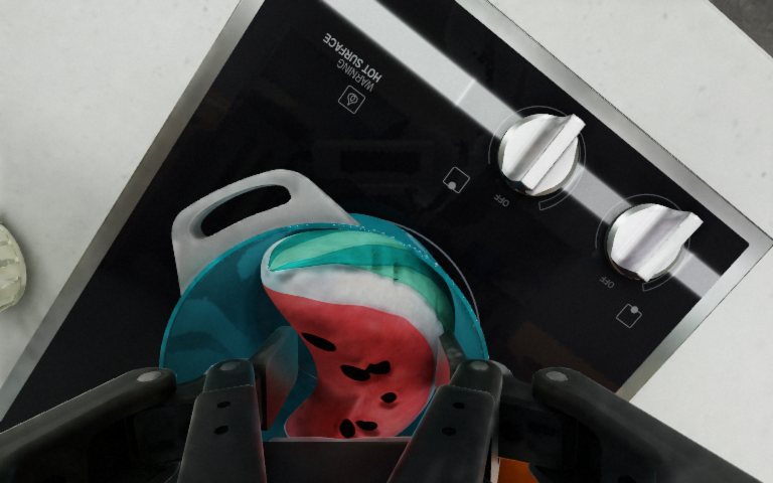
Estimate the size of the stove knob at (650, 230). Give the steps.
Physical span ≈ 4.0 cm
Edges: (623, 274), (666, 207)
Apparent span = √((666 − 623)² + (274 − 207)²) = 80 px
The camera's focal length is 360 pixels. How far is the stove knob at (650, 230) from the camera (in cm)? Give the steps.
Distance = focal length × physical span ÷ apparent span = 360 × 4.0 ÷ 80 = 18.0 cm
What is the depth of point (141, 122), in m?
0.19
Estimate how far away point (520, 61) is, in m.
0.18
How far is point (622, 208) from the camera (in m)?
0.20
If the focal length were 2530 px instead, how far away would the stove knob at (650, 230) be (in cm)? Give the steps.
Distance = focal length × physical span ÷ apparent span = 2530 × 4.0 ÷ 80 = 126.5 cm
